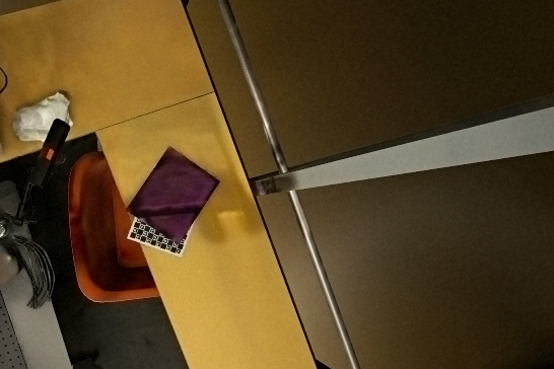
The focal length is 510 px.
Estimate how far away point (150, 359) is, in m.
2.599
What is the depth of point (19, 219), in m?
1.497
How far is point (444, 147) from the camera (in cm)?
93.2
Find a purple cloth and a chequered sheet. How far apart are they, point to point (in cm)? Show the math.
Purple cloth: pixel (163, 189), depth ≈ 186.4 cm
Chequered sheet: pixel (141, 233), depth ≈ 184.7 cm
Gap in the image plane ≈ 18.1 cm
Depth gap = 186.4 - 184.7 = 1.7 cm
Total distance = √(gap in the image plane² + depth gap²) = √(18.1² + 1.7²) = 18.2 cm
